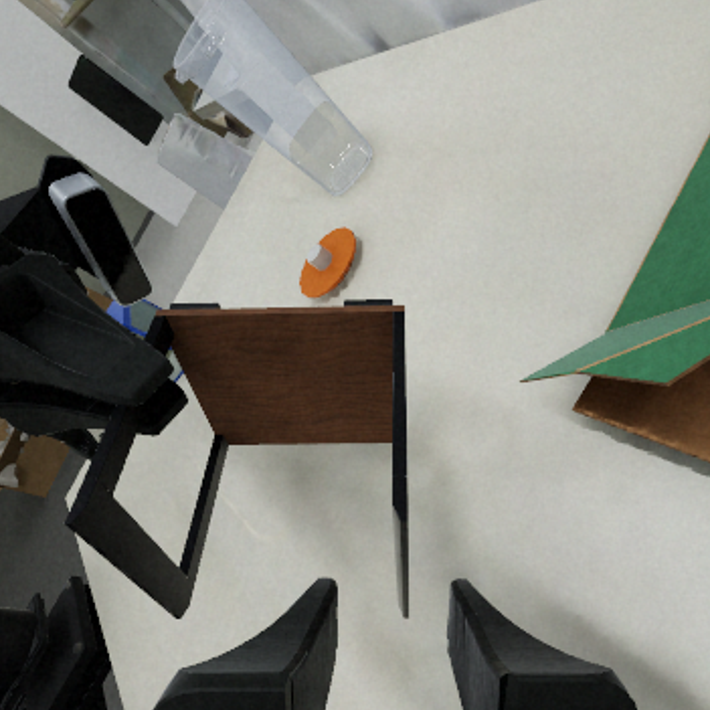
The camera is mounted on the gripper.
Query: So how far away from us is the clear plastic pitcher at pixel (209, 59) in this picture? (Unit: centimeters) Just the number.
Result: 44
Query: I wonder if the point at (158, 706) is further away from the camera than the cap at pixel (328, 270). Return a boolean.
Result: false
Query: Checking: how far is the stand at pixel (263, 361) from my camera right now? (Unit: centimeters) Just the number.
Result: 24
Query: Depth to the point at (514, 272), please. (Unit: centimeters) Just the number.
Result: 33
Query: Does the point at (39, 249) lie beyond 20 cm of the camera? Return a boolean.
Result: true
